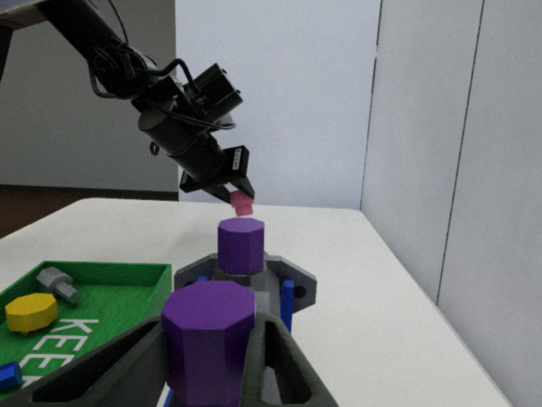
I need to know: is the plain yellow cap located at [35, 306] nearer the camera than the blue handled component located at [11, 376] is? Write 1 for yes and 0 for no. 0
Depth reading at the spot at [5, 248] (mm)? ~544 mm
how far is the blue handled component located at [11, 376] from the grey faceted component located at [51, 284] in real life
[mm] ~134 mm
farther from camera: the grey faceted component located at [51, 284] or the spot at [379, 388]? the grey faceted component located at [51, 284]
Give me the range from the camera to the spot at [408, 235]. [mm] ~534 mm
